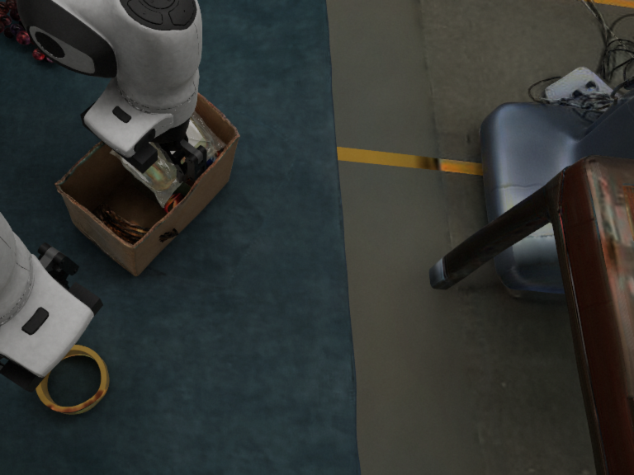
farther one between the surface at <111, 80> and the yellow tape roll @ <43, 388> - The yellow tape roll @ <43, 388>
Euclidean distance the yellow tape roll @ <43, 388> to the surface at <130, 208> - 29.9 centimetres
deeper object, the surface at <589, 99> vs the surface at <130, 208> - The surface at <589, 99>
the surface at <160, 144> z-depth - 77.0 centimetres
